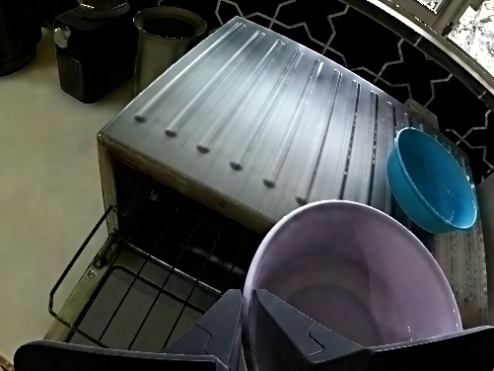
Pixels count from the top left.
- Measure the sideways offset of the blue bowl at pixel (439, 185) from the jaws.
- Around 234 millimeters right.
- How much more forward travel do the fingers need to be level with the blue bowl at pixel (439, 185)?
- 193 millimeters ahead.
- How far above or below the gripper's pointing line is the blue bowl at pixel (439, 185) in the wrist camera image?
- I'd say 21 millimeters up.
